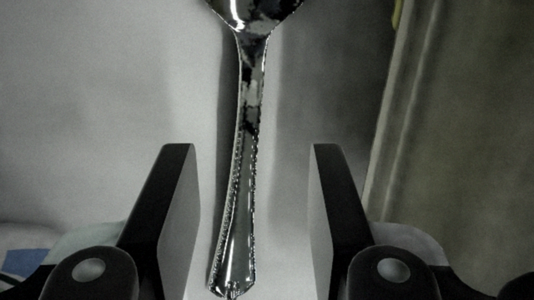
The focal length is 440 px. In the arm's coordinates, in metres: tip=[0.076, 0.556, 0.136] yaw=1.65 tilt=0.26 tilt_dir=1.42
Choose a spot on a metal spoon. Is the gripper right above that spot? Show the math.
Metal spoon: at (240, 227)
Going straight down, the gripper lands at: (218, 98)
Error right in the picture ≈ 0.005 m
Error up in the picture ≈ -0.053 m
Picture right, in the arm's axes = (cos(yaw), sin(yaw)) = (cos(1.65), sin(1.65)) = (-0.079, 0.997)
Picture up, in the arm's axes = (-sin(yaw), cos(yaw)) = (-0.997, -0.079)
Move = error right * picture right + error up * picture up = 0.005 * (-0.079, 0.997) + (-0.053) * (-0.997, -0.079) = (0.052, 0.009) m
New position = tip + move = (0.076, 0.556) + (0.052, 0.009) = (0.128, 0.565) m
Length of the move = sqrt(0.052^2 + 0.009^2) = 0.053 m
Lined up (within 0.02 m)? 0.053 >= 0.02, so no
